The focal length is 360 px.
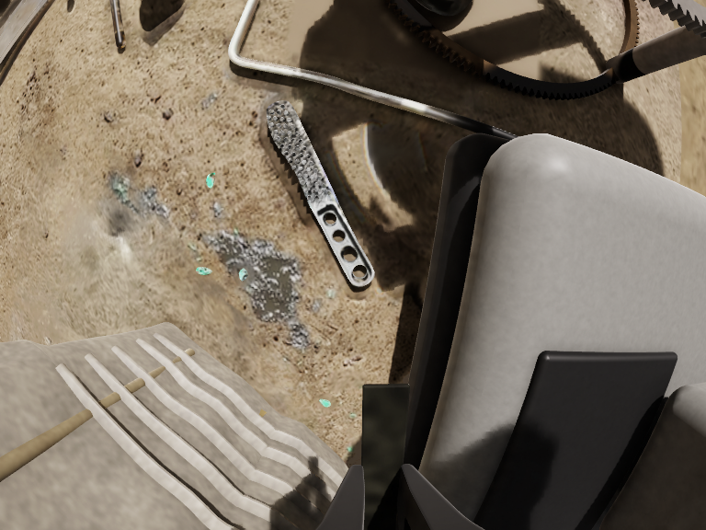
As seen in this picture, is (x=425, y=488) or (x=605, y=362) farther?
(x=605, y=362)

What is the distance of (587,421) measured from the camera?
20.4 cm

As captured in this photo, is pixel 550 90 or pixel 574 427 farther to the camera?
pixel 550 90

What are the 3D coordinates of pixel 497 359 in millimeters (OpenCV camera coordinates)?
(91, 59, 209)

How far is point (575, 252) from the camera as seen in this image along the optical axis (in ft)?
0.616

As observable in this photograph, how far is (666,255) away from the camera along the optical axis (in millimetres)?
191

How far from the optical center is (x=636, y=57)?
0.290 metres

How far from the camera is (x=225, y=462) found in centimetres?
24.8

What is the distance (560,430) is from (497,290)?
0.370 ft

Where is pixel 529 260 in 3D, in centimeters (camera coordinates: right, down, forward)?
(10.3, -0.2, 19.4)

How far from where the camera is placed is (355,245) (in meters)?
0.380

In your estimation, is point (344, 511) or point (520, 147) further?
point (520, 147)

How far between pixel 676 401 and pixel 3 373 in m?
0.454

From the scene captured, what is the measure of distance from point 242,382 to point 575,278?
340mm

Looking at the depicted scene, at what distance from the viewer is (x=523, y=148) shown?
198mm

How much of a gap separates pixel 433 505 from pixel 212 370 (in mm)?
349

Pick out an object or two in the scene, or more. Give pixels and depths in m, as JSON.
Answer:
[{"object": "thin metal rod", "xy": [121, 35], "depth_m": 0.321}, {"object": "long flat metal bar", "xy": [10, 41], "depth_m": 0.299}]

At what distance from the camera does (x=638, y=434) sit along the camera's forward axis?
8.31 inches
